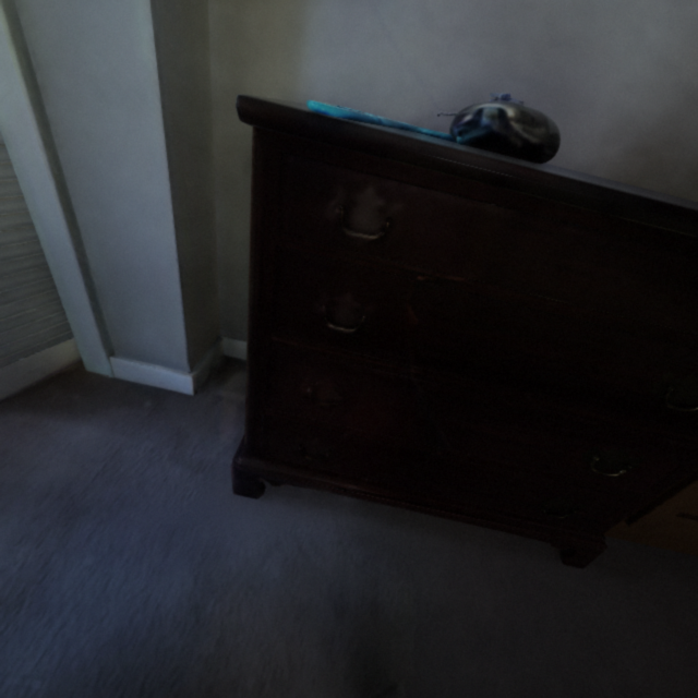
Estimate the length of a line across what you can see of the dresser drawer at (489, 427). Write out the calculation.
Actual span ≈ 76.0 cm
Endpoints: (266, 375), (671, 470)
Apparent span = sqrt((671 - 266)^2 + (470 - 375)^2) = 416 px
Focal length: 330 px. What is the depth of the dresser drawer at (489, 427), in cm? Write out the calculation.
Depth = focal length * actual span / apparent span = 330 * 76.0 / 416 = 60.3 cm
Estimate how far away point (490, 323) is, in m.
0.48
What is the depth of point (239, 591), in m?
0.64
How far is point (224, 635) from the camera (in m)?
0.59
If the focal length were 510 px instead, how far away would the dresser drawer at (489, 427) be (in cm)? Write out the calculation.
Depth = focal length * actual span / apparent span = 510 * 76.0 / 416 = 93.2 cm
